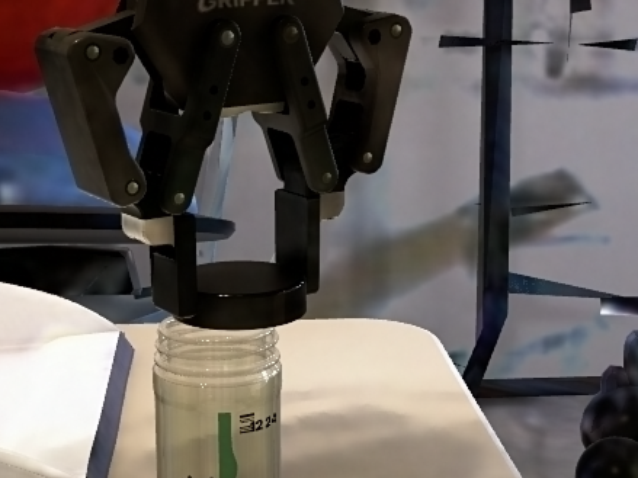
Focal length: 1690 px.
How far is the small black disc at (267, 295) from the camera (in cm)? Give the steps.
Actual size ≈ 4.1 cm
Edges: (198, 295), (306, 295)
Size in pixels = 306 - 198 = 108 px
Depth = focal length * actual size / size in pixels = 1690 * 4.1 / 108 = 64.2 cm
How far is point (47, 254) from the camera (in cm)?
251.9
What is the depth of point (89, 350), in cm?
89.4
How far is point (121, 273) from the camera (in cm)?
254.0
